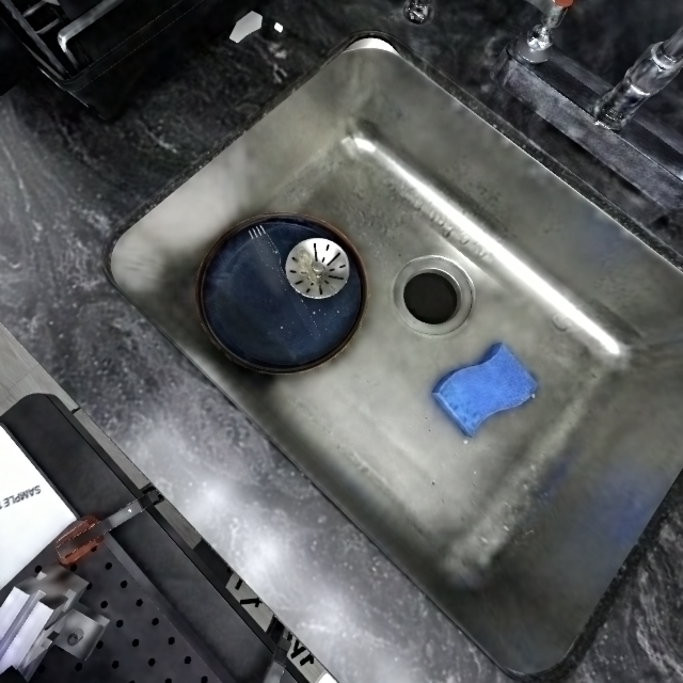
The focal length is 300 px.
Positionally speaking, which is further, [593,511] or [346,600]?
[593,511]

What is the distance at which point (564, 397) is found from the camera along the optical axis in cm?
41.2

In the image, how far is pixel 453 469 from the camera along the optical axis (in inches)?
15.41

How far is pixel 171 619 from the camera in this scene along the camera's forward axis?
0.320 metres

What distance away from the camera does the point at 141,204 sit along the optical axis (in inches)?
11.31

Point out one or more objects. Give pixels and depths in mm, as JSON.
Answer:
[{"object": "clear plastic fork", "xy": [301, 311], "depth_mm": 397}, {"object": "sink strainer", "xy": [331, 265], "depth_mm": 407}, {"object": "blue sponge", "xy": [486, 387], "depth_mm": 389}, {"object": "dark blue plate", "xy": [270, 343], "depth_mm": 390}]

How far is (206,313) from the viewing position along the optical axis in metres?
0.386

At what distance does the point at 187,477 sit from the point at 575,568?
1.175 feet

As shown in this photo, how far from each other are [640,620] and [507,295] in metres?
0.349

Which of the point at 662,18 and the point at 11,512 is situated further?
the point at 11,512

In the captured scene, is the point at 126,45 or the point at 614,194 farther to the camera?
the point at 614,194

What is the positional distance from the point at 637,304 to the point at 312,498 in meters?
0.435

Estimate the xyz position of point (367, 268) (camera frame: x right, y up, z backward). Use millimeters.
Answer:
(38, 107, -442)

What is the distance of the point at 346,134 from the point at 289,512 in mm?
494

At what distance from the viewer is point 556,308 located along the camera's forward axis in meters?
0.429

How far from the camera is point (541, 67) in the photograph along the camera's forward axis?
0.304 metres

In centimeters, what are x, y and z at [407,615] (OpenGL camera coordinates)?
(5.0, -20.9, -23.1)

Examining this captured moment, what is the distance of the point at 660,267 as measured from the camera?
1.044 feet
